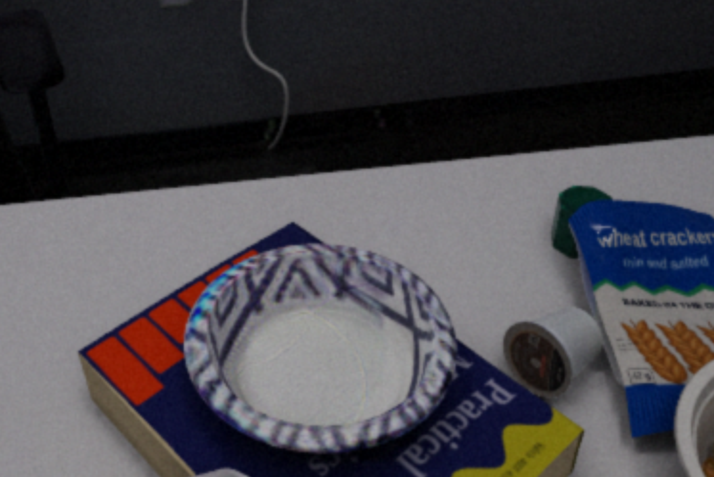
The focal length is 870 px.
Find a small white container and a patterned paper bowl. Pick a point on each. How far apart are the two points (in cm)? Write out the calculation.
Small white container: pixel (573, 347), depth ≈ 53.0 cm
Patterned paper bowl: pixel (330, 386), depth ≈ 50.4 cm
Offset in the image plane ≈ 15.0 cm
Depth offset = 53.0 - 50.4 = 2.6 cm
Total distance = √(offset in the image plane² + depth offset²) = √(15.0² + 2.6²) = 15.2 cm
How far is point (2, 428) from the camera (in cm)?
55.0
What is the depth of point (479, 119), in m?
2.05
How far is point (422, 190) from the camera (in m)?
0.71
